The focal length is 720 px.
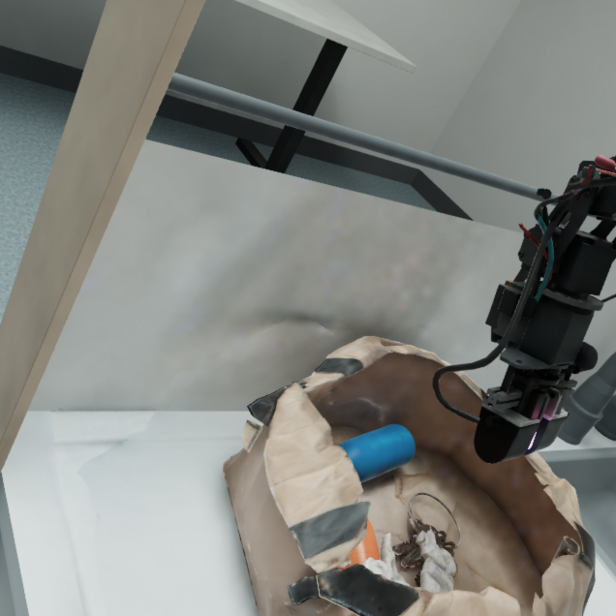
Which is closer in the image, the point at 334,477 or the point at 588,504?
the point at 334,477

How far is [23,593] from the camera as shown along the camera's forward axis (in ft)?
1.18

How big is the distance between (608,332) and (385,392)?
11.72 inches

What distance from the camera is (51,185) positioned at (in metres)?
0.36

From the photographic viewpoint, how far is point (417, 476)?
0.59 metres

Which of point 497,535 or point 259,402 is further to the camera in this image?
point 497,535

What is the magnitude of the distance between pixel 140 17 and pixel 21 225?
72.13 inches

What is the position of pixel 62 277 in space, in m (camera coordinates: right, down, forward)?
(-0.116, -0.014, 0.337)

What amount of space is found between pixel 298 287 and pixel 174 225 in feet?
0.37

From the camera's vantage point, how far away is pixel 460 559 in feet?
1.74

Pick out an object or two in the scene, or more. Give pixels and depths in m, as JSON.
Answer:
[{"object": "blue bottle", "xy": [370, 446], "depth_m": 0.534}, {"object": "crumpled white paper", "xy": [440, 581], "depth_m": 0.467}]

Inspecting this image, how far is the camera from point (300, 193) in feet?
1.43

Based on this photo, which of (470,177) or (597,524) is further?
(597,524)

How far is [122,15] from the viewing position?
30.7 centimetres

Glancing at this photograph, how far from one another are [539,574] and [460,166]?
1.053 feet

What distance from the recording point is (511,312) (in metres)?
0.44

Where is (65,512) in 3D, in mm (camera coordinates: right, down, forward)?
(-138, 117, 409)

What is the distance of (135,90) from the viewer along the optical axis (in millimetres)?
289
